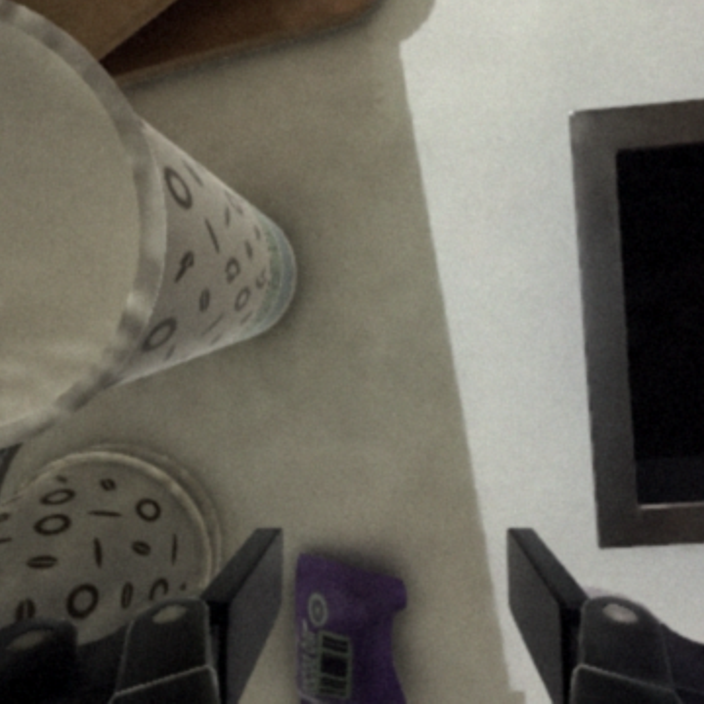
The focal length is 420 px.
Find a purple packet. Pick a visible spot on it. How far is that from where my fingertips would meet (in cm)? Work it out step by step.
Where the fingertips would meet: pixel (395, 556), depth ~ 11.9 cm
Purple packet: pixel (347, 638), depth ~ 16.7 cm
Forward = object depth - fingertip depth = 16.7 - 11.9 = 4.8 cm
Right of the fingertips ~ -1.9 cm
Down from the fingertips ~ 5.8 cm
Distance = sqrt(forward**2 + right**2 + down**2) = sqrt(4.8**2 + (-1.9)**2 + 5.8**2) = 7.8 cm
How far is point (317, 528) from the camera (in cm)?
18.5
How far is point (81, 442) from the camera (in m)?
0.183
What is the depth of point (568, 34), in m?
0.173
